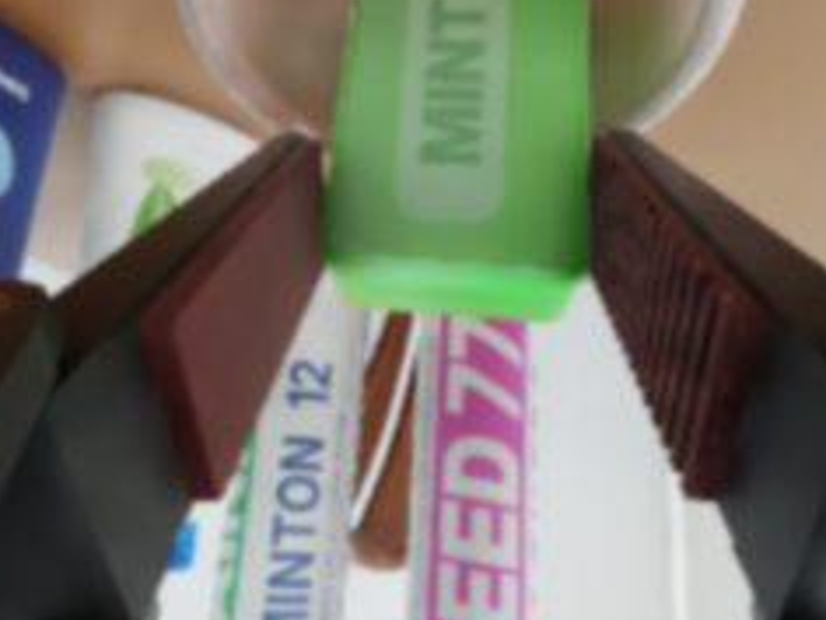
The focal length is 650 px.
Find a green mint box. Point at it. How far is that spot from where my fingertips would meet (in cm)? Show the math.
Where the fingertips would meet: pixel (455, 195), depth ≈ 12.0 cm
Green mint box: pixel (488, 40), depth ≈ 12.3 cm
Forward = object depth − fingertip depth = 12.3 − 12.0 = 0.3 cm
Right of the fingertips ≈ 0.6 cm
Down from the fingertips ≈ -3.0 cm
Straight-line distance = √(forward² + right² + down²) = √(0.3² + 0.6² + (-3.0)²) = 3.1 cm
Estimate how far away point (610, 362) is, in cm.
142.2
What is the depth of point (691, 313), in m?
0.064
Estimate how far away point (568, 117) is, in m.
0.118
